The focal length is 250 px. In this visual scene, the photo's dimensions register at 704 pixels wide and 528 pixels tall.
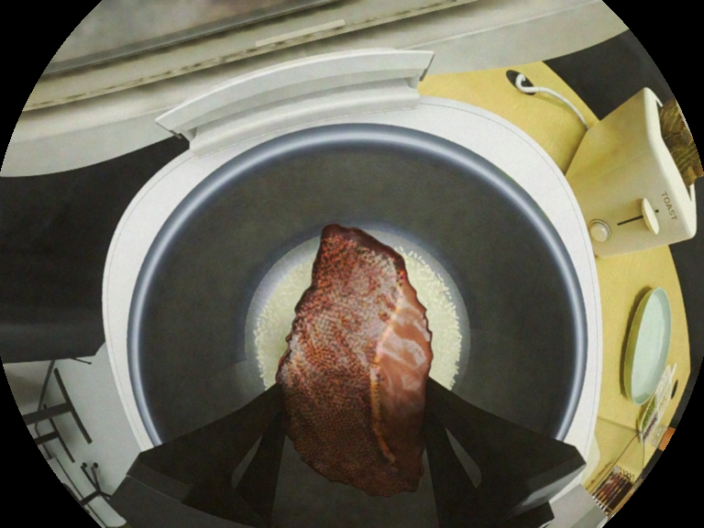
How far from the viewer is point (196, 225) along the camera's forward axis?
87mm

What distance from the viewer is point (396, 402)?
0.093 m

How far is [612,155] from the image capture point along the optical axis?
13.8cm

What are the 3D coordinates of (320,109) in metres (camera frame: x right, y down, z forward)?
(-0.011, -0.056, 0.079)

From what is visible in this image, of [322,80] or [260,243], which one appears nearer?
[322,80]

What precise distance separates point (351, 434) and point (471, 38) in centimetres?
15.7

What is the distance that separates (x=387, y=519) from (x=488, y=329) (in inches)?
5.56

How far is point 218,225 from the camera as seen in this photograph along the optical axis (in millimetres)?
100

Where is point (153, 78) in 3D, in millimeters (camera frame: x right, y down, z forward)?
(-58, -55, 42)

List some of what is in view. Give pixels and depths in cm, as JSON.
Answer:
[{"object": "rice cooker inner pot", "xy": [543, 353], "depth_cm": 9.5}, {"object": "toaster", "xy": [612, 196], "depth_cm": 15.1}, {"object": "brown meat slice", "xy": [360, 397], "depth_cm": 9.4}]

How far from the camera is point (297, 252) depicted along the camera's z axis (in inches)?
7.35

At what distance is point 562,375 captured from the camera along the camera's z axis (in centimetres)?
7.8

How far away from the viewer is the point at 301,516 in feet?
0.286

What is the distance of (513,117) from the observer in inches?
9.99

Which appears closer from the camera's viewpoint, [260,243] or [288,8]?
[288,8]

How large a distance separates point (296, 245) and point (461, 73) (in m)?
0.336

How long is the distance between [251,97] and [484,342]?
19.6 centimetres

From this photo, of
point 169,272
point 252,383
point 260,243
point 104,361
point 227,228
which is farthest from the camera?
point 104,361
